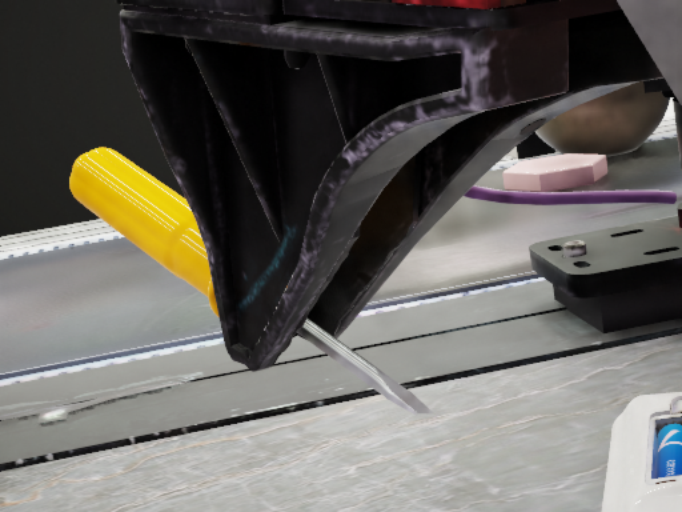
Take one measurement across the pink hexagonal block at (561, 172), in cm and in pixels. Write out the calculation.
Actual size ≈ 7.1 cm
Opposite edges: (503, 181), (607, 165)
Size in the image = √((607 - 503)² + (181 - 165)²) = 105 px
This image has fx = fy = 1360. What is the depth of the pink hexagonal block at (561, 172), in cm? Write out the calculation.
Depth = focal length · actual size / size in the image = 1360 · 7.1 / 105 = 92.0 cm
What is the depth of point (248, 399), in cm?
55.8
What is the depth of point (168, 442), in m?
0.525
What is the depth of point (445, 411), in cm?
50.9
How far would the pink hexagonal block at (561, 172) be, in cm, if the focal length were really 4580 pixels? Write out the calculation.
Depth = focal length · actual size / size in the image = 4580 · 7.1 / 105 = 309.7 cm
